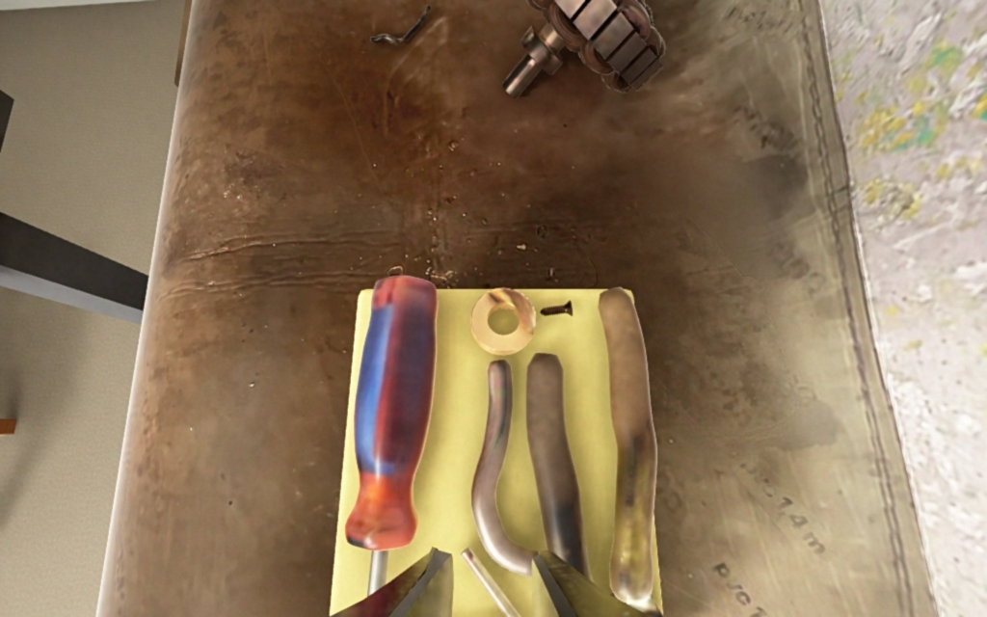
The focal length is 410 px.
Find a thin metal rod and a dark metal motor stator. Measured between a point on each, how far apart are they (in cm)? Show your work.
Thin metal rod: at (467, 556), depth ≈ 15.2 cm
Dark metal motor stator: at (626, 42), depth ≈ 22.7 cm
Offset in the image plane ≈ 25.4 cm
Depth offset = 22.7 - 15.2 = 7.5 cm
Total distance = √(offset in the image plane² + depth offset²) = √(25.4² + 7.5²) = 26.5 cm
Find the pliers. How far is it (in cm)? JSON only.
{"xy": [615, 307], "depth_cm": 16.6}
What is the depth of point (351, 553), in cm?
15.6
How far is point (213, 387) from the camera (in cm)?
24.9
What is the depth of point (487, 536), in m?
0.15
